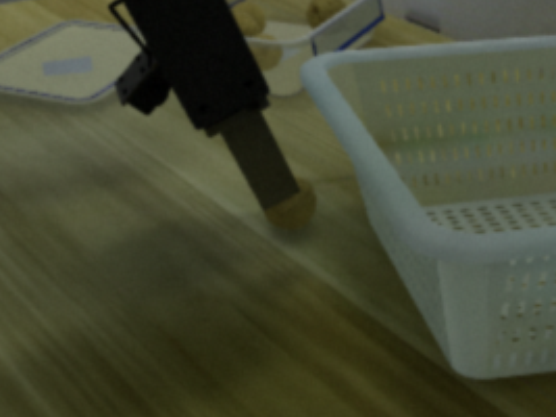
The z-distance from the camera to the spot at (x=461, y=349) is 0.534 m.
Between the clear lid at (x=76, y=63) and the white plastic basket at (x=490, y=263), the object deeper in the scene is the clear lid.
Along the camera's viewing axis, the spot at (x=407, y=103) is 0.704 m out.
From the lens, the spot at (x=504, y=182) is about 0.724 m away.
